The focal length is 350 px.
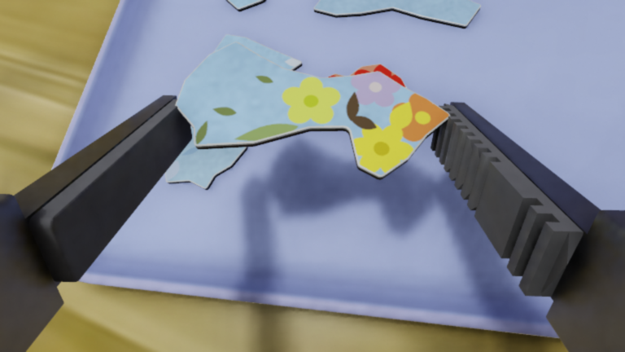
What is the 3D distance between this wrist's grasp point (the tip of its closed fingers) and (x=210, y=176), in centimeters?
6.0

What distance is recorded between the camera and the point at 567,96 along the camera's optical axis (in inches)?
5.24

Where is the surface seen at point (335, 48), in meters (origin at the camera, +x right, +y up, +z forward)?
(0.010, 0.056, 0.156)

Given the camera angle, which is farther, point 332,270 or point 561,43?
point 561,43

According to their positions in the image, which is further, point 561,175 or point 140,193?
point 561,175

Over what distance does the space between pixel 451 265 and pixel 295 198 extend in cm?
5.8

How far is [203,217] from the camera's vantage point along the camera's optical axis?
0.440ft

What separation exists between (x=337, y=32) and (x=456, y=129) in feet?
0.323

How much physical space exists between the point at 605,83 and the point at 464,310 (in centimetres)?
10.3

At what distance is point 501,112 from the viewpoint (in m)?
0.134

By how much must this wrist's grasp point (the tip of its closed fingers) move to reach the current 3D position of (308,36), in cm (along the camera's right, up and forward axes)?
(-0.2, 4.9, 6.4)

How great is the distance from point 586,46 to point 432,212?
3.67 inches

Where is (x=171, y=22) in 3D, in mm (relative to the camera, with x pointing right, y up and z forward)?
(-70, 76, 176)

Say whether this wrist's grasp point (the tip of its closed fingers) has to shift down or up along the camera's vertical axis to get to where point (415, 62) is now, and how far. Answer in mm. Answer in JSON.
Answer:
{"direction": "up", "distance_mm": 33}

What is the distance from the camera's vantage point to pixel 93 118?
152mm

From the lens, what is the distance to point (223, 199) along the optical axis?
13.6 cm

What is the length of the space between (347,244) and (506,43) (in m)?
0.105

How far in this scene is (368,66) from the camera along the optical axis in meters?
0.148

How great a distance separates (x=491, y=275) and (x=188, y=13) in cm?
17.5

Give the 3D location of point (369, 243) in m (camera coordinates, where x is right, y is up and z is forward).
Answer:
(0.020, -0.023, 0.123)

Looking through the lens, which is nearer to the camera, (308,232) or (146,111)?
(146,111)

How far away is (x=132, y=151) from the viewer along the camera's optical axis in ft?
0.220

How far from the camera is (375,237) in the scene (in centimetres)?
12.3

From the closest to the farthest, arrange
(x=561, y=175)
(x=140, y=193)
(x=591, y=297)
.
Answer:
(x=591, y=297) < (x=140, y=193) < (x=561, y=175)

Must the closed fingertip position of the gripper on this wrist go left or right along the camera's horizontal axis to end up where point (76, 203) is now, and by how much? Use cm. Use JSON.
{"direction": "left", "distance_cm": 3.4}

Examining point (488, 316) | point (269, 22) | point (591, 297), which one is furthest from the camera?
point (269, 22)

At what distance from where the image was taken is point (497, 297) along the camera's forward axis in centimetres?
10.9
